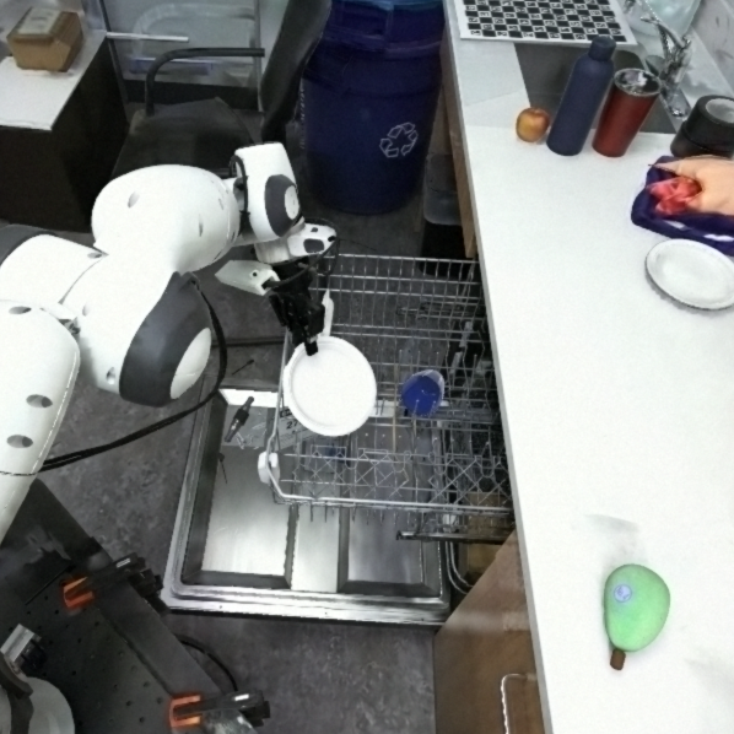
Between the small white plate @ x=689, y=284 and the blue cup @ x=425, y=389, the one that lies farther from the camera is the blue cup.
Between the checkered board @ x=506, y=3 and point x=189, y=302, the one that lies farther from the camera is the checkered board @ x=506, y=3.
Between point x=546, y=341 and point x=329, y=652, the one that lies farther from the camera is point x=329, y=652.
Between point x=469, y=552 and point x=674, y=303, the one that lies farther from the camera is point x=469, y=552.
Looking through the camera, point x=371, y=588 is about 4.6 ft away.
Going straight from the checkered board @ x=506, y=3 to the small white plate @ x=689, y=284 covers 3.2 ft.
Going straight from the blue cup @ x=425, y=389 to point x=154, y=566 covers 2.9 ft.
